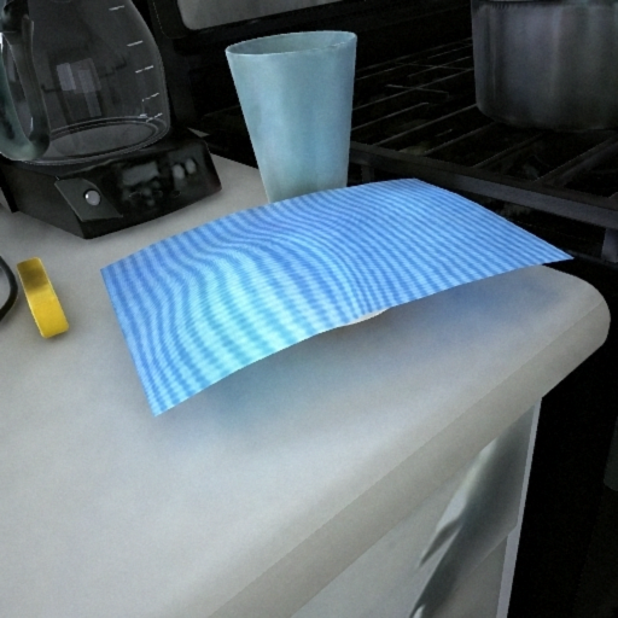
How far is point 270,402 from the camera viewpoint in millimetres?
282

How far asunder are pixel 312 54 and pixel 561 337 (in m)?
0.22

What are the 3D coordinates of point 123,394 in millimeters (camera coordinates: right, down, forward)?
(-96, 44, 299)

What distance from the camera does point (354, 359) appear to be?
30.5cm

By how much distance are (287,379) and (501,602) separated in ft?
1.23

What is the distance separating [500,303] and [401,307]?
57mm

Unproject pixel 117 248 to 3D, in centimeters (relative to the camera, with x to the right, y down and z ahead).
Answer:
(-14.9, -4.8, 45.1)

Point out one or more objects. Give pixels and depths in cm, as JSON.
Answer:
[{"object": "blue fabric", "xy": [354, 255], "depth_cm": 31.6}, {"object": "teal cup", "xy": [281, 85], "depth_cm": 36.4}, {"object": "black coffee maker", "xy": [101, 191], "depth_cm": 46.7}, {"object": "black stovetop", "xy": [594, 211], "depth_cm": 34.9}]

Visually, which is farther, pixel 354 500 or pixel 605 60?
pixel 605 60

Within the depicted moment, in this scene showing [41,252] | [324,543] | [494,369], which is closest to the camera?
[324,543]

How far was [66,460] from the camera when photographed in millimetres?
263

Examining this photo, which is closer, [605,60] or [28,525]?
[28,525]

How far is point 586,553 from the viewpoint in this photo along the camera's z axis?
0.50 m

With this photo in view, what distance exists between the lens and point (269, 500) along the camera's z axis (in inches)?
9.18

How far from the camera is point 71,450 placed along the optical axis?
10.55 inches

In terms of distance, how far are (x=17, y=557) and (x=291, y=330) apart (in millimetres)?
142

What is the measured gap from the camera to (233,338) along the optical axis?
10.51 inches

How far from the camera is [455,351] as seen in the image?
302 mm
